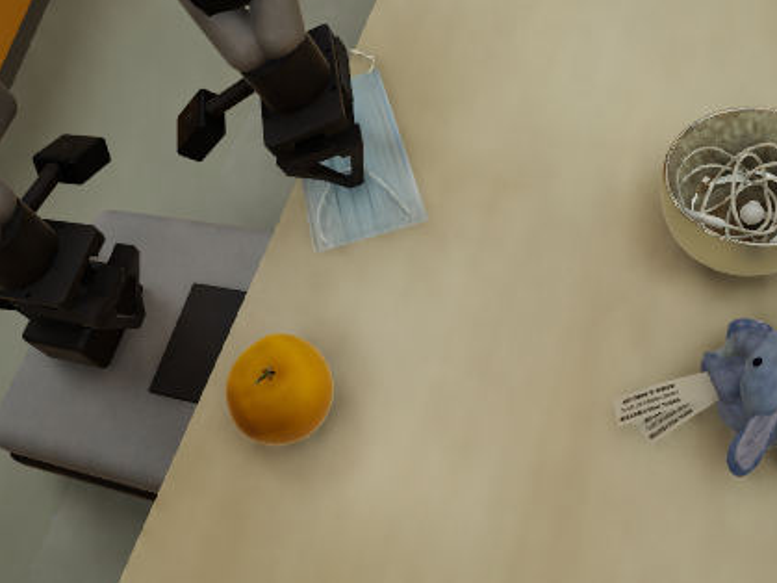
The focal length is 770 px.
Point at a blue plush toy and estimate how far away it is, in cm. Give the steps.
Location: (768, 366)
Edge pixels: (760, 462), (776, 330)
Span in the image = √((776 − 760)² + (462 − 330)²) = 133 px
Real span ≈ 7.5 cm
Depth = focal length × real span ÷ span in the image = 770 × 7.5 ÷ 133 = 43.4 cm
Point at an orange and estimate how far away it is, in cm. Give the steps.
Location: (286, 390)
Edge pixels: (239, 430), (318, 351)
Span in the image = √((318 − 239)² + (430 − 351)²) = 112 px
Real span ≈ 7.5 cm
Depth = focal length × real span ÷ span in the image = 770 × 7.5 ÷ 112 = 51.6 cm
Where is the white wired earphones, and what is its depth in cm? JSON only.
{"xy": [750, 216], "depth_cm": 52.8}
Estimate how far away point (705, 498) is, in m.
0.47
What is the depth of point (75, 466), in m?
1.24
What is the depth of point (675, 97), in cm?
62.2
